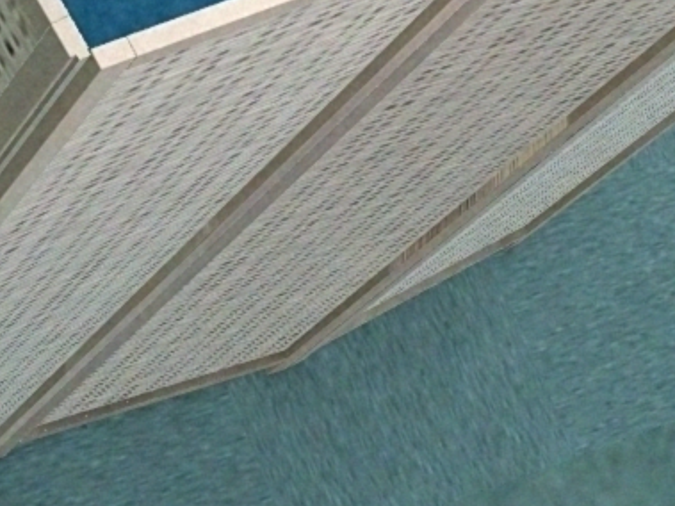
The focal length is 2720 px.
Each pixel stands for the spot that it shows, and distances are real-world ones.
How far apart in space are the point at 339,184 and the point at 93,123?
0.800 metres

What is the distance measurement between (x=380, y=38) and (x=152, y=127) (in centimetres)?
24.8

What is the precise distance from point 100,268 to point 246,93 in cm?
50.2

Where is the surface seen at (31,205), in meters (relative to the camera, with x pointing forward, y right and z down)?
(2.403, -0.271, -0.042)

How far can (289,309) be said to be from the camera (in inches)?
141.61

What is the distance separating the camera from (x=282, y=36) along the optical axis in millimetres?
2273

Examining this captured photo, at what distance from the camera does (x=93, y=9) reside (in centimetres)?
317.4

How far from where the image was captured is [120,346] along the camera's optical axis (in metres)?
3.330

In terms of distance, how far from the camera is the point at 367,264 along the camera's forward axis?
3514 millimetres

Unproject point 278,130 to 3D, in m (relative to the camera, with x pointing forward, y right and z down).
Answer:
(2.641, -0.057, -0.119)

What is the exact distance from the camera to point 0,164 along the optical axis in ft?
7.234

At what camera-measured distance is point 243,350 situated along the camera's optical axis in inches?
147.72

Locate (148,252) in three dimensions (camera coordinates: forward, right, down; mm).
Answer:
(2909, -202, -1)

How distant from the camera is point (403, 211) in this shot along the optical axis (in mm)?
3280

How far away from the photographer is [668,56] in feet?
9.775
